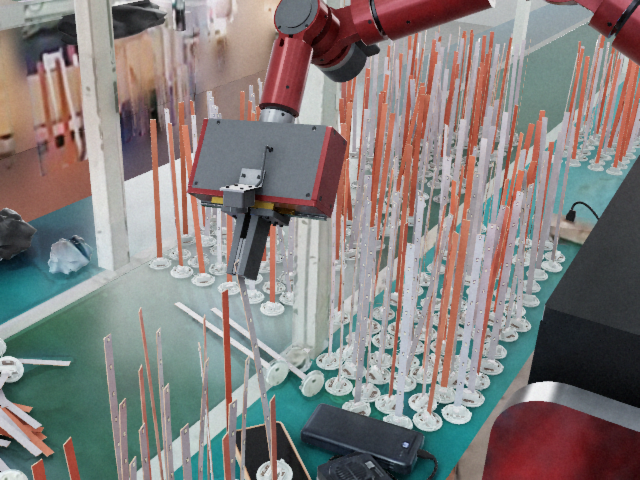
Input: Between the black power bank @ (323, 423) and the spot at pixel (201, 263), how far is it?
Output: About 47.3 centimeters
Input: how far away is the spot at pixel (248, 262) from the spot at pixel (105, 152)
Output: About 68.7 centimeters
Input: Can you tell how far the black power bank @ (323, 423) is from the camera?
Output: About 106.2 centimeters
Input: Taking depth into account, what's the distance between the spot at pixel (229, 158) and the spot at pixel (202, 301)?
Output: About 62.5 centimeters
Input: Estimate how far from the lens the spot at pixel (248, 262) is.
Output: About 76.2 centimeters
